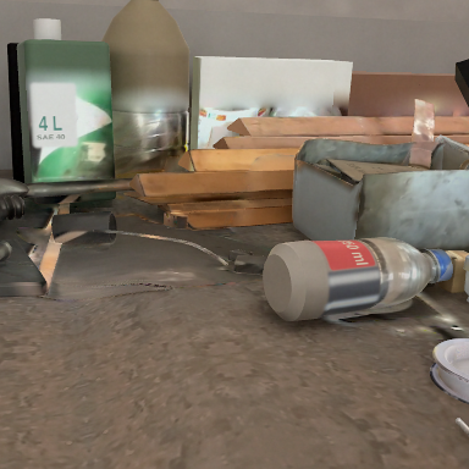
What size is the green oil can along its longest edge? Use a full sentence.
At its longest, the green oil can measures roughly 0.173 meters.

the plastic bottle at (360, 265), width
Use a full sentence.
To fit around the plastic bottle at (360, 265), the fingers should spread 0.058 meters.

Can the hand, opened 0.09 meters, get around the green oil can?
No

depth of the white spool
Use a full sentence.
The white spool sits 0.474 meters from the camera.

